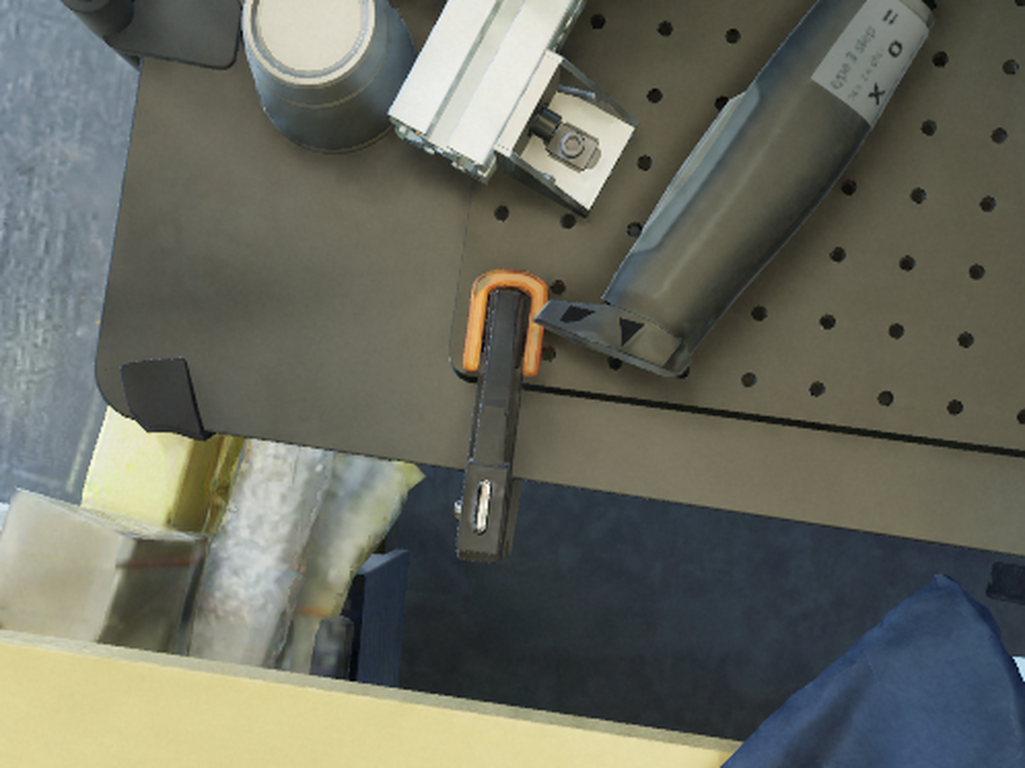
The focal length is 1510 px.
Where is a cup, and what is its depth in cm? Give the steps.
Pixel: (297, 23)
Edges: (255, 85), (398, 14)
Size in pixels = sqrt((398 - 255)^2 + (85 - 14)^2) = 160 px
Physical size: about 5.9 cm
Depth = focal length * physical size / size in pixels = 1510 * 5.9 / 160 = 55.7 cm
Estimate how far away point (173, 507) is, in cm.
99.9
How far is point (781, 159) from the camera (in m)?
0.533
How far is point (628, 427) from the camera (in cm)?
58.9
